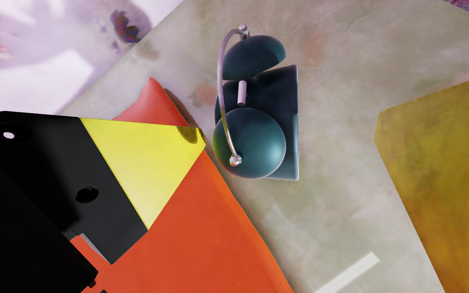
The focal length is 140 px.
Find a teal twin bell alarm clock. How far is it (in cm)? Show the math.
Position in the image: (241, 103)
Opposite edges: (255, 35), (255, 179)
Size in the image = 179 - 35 = 144 px
Actual size ≈ 7.2 cm
Distance from the camera = focal length × actual size / size in the image = 140 × 7.2 / 144 = 7.0 cm
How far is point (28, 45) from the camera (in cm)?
16.9
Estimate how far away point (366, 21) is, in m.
0.153
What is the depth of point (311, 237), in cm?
12.9
